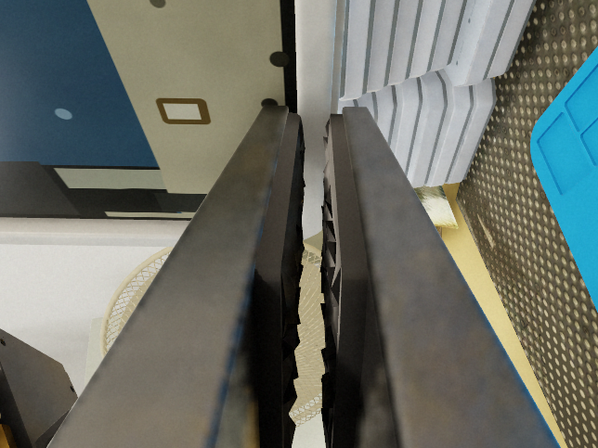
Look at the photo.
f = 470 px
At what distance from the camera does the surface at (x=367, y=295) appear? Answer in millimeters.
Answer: 35
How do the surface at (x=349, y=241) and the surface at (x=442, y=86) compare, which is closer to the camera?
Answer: surface at (x=349, y=241)
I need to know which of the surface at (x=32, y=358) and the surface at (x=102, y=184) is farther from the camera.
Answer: surface at (x=32, y=358)
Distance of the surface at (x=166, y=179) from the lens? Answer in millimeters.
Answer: 92
